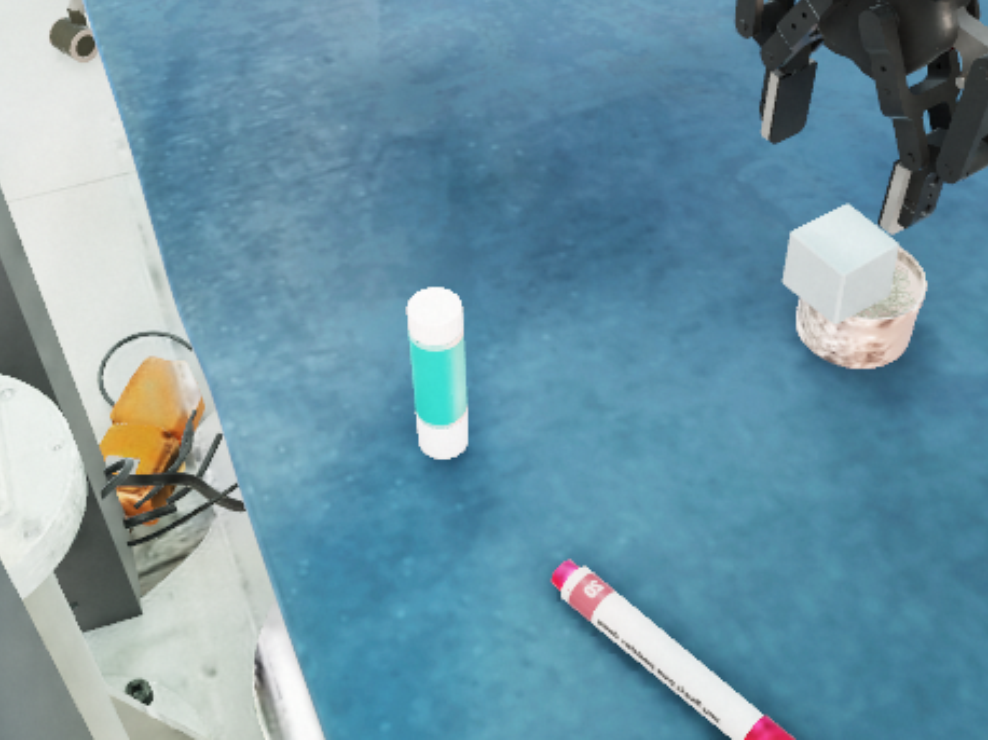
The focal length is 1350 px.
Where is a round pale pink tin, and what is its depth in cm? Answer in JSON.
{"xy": [818, 337], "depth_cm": 67.7}
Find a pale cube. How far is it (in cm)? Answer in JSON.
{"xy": [833, 268], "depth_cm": 62.7}
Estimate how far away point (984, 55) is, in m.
0.488
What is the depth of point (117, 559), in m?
1.321
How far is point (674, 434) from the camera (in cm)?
65.1
